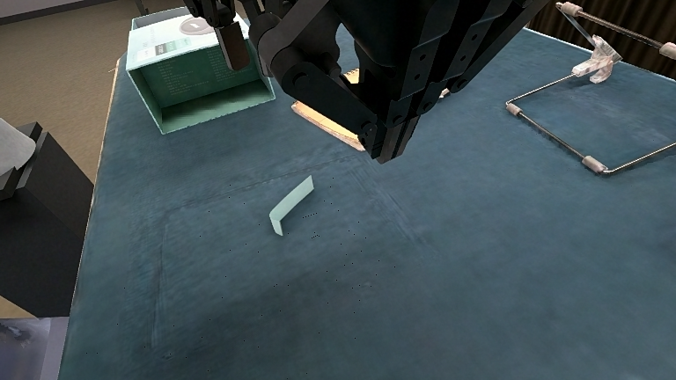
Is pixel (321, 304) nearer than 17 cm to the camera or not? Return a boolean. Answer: false
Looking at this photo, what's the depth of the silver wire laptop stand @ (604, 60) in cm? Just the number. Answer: 41
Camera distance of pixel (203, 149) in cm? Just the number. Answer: 42
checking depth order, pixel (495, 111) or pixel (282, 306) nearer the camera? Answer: pixel (282, 306)
